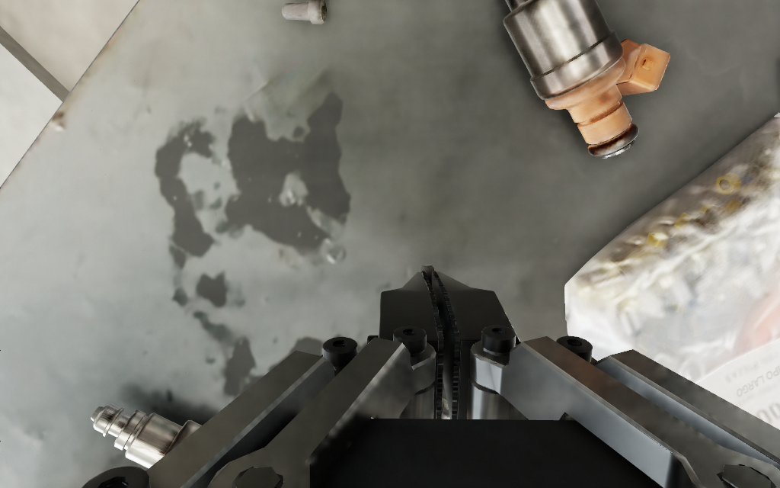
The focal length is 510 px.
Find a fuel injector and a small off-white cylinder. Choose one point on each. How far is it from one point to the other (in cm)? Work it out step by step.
Fuel injector: pixel (571, 33), depth ~ 13.0 cm
Small off-white cylinder: pixel (308, 9), depth ~ 14.6 cm
Difference across the image ~ 7.1 cm
Depth difference = 14.6 - 13.0 = 1.6 cm
Total distance = sqrt(difference across the image**2 + depth difference**2) = sqrt(7.1**2 + 1.6**2) = 7.3 cm
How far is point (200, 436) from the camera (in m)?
0.061
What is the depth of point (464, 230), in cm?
17.0
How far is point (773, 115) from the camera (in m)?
0.157
